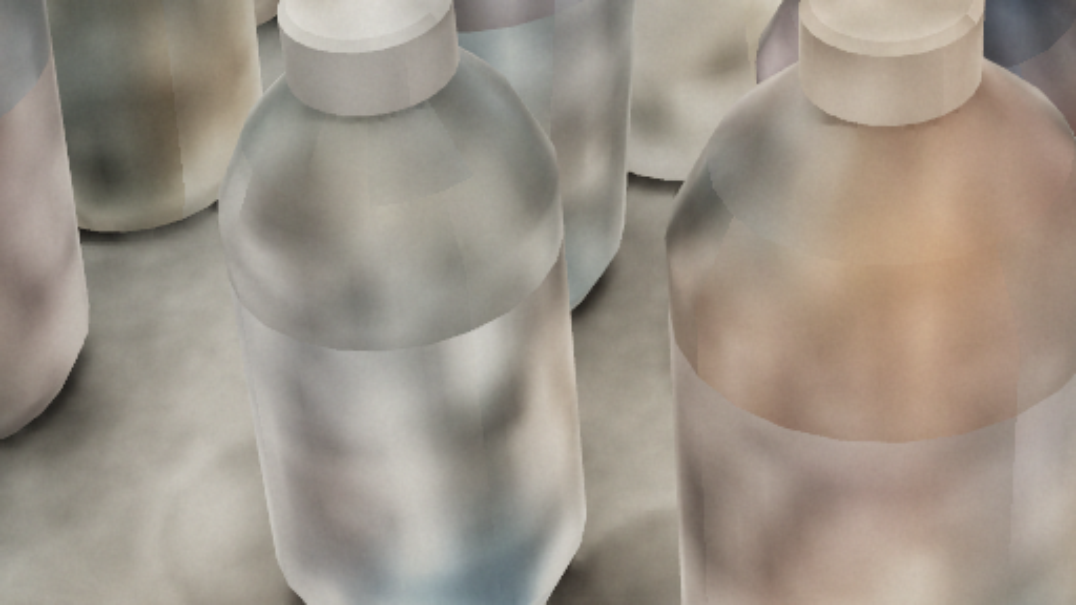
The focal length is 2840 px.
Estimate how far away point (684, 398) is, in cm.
59.7
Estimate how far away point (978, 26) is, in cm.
54.6
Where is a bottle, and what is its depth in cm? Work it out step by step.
Location: (421, 139)
Edge pixels: (235, 316), (569, 289)
Apparent size = sqrt((569 - 235)^2 + (316 - 289)^2) = 335 px
Real size ≈ 7.5 cm
Distance from the camera = focal length * real size / apparent size = 2840 * 7.5 / 335 = 63.6 cm
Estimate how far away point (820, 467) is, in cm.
57.0
